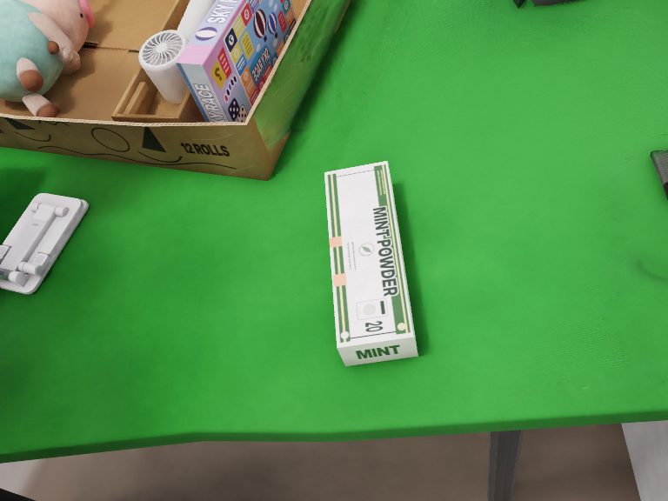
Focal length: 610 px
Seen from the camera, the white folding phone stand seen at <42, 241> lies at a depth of 62.5 centimeters.
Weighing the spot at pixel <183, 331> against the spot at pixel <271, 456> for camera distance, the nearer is the spot at pixel <183, 331>.
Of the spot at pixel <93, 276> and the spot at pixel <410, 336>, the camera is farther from the spot at pixel <93, 276>.
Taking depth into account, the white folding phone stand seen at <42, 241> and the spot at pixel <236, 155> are 22.0 centimeters apart.
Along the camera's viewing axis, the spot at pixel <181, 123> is 58.8 centimeters out.
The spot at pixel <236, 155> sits 60.4 centimeters from the camera.
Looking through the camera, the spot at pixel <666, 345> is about 45.4 centimeters away.
